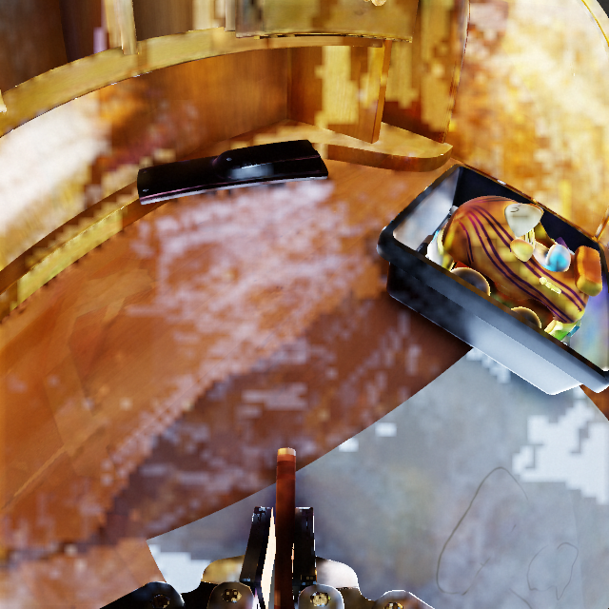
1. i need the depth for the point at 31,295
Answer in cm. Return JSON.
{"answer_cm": 20.5}
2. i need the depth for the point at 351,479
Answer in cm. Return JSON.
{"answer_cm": 13.7}
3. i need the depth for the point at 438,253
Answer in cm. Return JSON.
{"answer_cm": 19.6}
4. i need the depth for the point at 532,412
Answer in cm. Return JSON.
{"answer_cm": 15.2}
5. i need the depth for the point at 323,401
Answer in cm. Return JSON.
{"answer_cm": 16.5}
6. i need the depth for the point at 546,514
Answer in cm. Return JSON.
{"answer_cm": 11.1}
